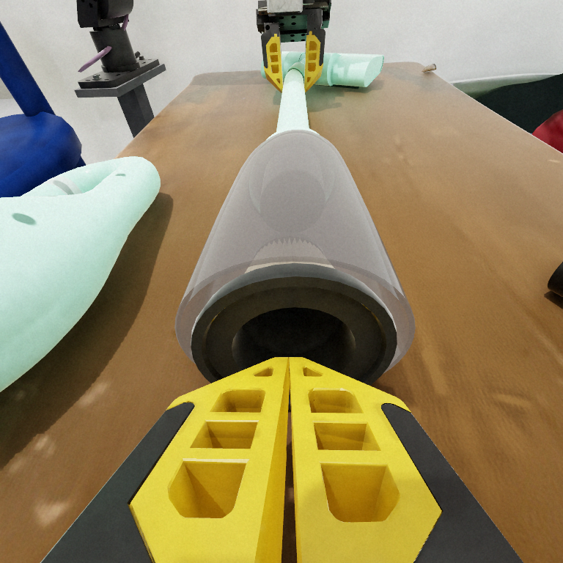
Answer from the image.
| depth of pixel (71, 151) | 17.2 inches. |
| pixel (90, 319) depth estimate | 6.5 inches. |
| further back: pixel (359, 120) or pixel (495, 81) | Pixel (495, 81). |
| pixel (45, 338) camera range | 4.8 inches. |
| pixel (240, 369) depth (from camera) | 4.2 inches. |
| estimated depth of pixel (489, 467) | 4.2 inches. |
